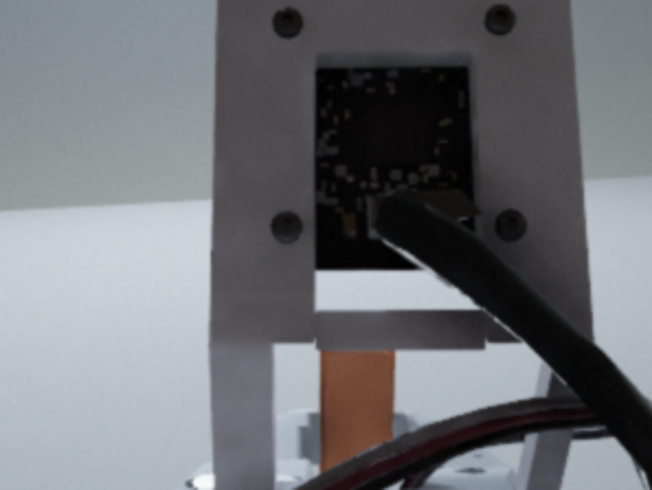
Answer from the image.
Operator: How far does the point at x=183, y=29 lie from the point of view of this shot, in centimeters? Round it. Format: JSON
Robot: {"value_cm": 188}
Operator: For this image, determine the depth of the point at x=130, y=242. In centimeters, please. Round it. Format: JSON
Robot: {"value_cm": 153}
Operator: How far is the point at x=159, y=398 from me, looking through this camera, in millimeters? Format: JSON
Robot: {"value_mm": 830}
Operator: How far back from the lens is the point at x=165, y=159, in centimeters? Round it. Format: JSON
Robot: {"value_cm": 192}
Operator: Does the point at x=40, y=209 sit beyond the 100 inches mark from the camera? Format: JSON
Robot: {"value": false}
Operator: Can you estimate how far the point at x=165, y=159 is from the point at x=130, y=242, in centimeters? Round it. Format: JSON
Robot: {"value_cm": 43}
